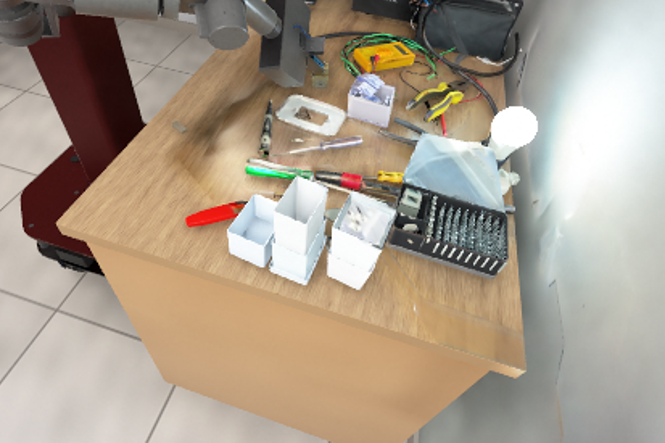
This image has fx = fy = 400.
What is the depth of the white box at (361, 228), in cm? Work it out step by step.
True span: about 9.1 cm
Edge pixels: (348, 262), (373, 198)
Apparent span = sqrt((373 - 348)^2 + (262 - 198)^2) = 69 px
Depth = focal length * true span / apparent span = 400 * 9.1 / 69 = 52.8 cm
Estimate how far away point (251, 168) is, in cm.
65.5
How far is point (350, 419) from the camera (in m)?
0.873
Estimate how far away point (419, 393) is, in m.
0.664
